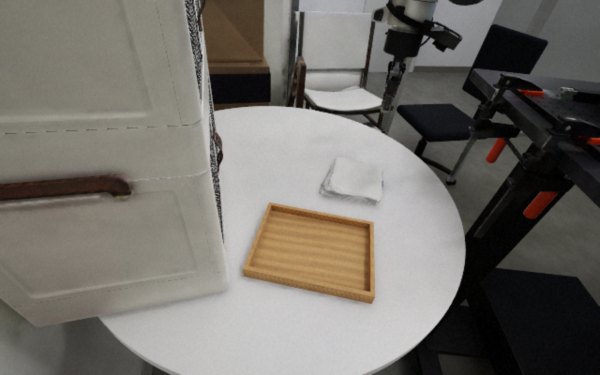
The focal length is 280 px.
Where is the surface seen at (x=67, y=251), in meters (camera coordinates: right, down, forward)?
(-0.293, 0.081, 0.353)

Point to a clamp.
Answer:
(537, 180)

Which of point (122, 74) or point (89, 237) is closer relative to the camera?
point (122, 74)

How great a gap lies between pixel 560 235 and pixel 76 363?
2364 millimetres

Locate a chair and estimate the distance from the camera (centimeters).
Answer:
(331, 43), 159.6 centimeters

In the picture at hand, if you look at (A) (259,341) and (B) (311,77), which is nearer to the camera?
(A) (259,341)

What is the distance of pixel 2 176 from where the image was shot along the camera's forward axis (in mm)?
270

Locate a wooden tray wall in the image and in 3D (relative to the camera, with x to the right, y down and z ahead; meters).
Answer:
(293, 212), at (-0.014, 0.057, 0.640)

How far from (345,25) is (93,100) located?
1.602m

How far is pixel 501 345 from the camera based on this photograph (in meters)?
1.017

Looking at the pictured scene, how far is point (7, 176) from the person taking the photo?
0.891ft

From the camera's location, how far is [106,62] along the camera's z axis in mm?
232

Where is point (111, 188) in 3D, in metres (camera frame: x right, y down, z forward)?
(-0.202, 0.002, 0.301)

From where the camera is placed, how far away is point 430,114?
1813 mm

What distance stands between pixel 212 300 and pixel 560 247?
2.059 meters

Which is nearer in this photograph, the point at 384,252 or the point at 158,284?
the point at 158,284

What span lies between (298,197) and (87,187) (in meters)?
0.464

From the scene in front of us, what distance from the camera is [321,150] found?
2.862 ft

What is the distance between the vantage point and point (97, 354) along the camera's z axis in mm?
679

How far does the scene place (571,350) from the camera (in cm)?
98.5

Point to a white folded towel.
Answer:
[356,174]
